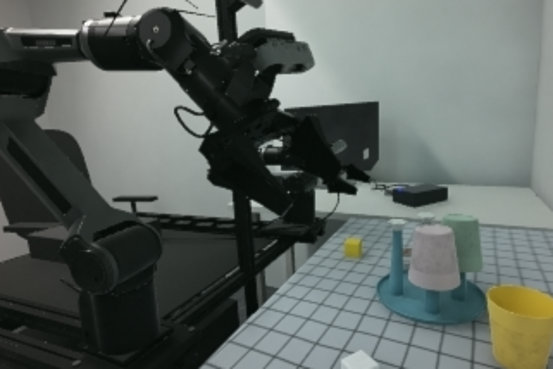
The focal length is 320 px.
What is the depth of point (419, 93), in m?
1.566
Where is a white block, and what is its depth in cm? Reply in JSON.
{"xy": [366, 368], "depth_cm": 35.5}
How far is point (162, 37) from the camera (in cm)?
31.9
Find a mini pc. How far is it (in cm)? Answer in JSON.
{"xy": [412, 195], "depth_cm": 118.9}
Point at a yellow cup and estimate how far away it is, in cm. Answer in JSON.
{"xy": [531, 328], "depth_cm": 35.4}
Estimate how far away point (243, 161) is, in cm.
26.3
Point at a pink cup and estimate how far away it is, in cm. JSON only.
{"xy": [440, 261], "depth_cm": 46.3}
